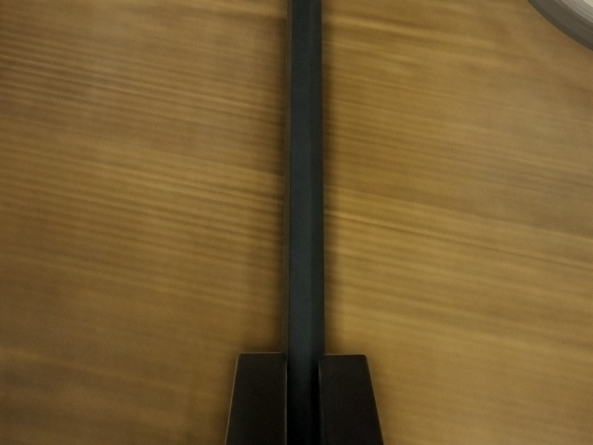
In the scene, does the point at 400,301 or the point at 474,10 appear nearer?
the point at 400,301

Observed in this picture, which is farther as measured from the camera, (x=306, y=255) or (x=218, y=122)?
(x=218, y=122)

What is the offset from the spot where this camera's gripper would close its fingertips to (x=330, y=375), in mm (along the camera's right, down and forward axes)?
(4, -7, -9)

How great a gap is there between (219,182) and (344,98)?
3.1 cm

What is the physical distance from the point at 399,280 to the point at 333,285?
0.012m

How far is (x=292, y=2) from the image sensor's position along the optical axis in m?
0.126

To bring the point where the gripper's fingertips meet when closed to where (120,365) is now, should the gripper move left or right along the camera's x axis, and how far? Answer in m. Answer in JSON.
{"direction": "left", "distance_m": 0.031}

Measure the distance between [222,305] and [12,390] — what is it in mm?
38

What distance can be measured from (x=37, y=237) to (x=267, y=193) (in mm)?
43

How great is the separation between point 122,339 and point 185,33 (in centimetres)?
6.4

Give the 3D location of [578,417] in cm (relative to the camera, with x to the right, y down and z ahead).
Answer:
(4.8, 3.3, 11.2)

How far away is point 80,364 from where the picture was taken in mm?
113

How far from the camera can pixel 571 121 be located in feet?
0.434

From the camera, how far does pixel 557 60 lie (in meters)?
0.137

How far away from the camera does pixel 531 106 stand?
133 mm

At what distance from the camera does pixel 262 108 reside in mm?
131

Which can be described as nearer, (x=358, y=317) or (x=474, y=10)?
(x=358, y=317)

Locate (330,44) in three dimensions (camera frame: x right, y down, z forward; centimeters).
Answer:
(0.7, -3.7, 13.7)

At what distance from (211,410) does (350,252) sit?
3.7 cm

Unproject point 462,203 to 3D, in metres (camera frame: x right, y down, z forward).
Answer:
(0.032, -0.004, 0.125)

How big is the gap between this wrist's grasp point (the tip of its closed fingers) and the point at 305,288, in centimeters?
1.8

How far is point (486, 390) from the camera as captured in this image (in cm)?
11.4

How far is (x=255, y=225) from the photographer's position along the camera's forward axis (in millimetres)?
123

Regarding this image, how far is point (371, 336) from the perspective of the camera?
0.116 meters
